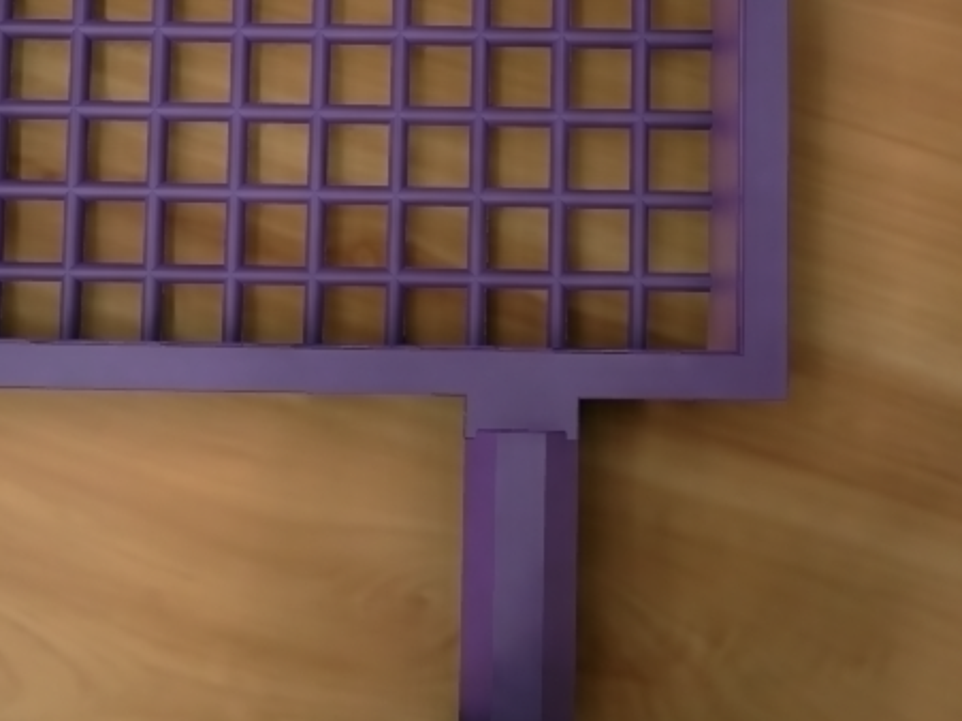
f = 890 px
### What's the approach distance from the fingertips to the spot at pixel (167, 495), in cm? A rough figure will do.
~3 cm.

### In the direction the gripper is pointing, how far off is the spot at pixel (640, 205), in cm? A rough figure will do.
~5 cm.

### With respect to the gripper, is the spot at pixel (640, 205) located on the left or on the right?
Right.

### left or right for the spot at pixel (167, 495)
Left.

